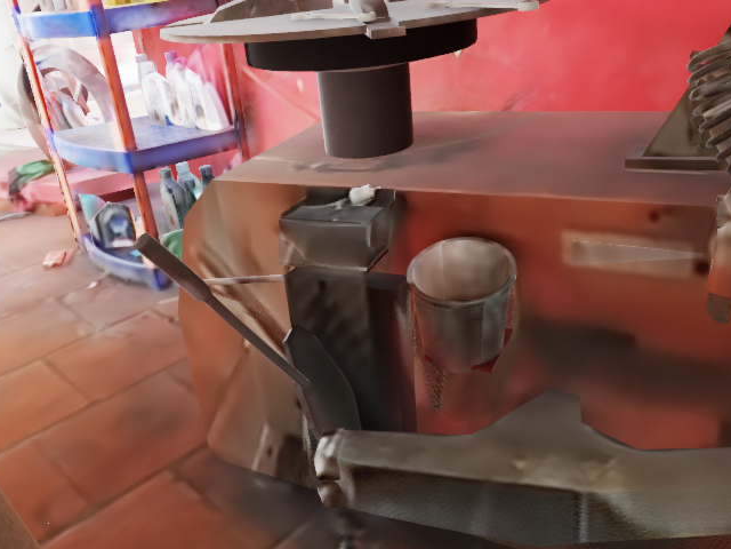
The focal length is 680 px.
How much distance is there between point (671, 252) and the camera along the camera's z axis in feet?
2.444

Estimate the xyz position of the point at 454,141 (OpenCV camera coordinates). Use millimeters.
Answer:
(135, -203, 1039)

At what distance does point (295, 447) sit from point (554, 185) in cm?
63.9

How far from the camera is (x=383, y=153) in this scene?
1.008 metres

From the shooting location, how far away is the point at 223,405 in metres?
1.208

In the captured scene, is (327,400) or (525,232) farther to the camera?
(327,400)

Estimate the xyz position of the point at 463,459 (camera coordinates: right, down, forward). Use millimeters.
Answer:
(103, 194, 716)

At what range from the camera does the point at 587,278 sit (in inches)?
31.52

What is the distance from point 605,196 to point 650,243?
0.231 feet

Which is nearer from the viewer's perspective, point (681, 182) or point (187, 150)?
point (681, 182)

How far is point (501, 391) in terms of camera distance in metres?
0.923

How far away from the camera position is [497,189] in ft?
2.711

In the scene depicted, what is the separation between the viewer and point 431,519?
29.08 inches

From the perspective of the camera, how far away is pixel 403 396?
0.921m

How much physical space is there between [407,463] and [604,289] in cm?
30.7

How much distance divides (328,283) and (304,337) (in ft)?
0.252

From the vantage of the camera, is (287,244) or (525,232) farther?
(287,244)
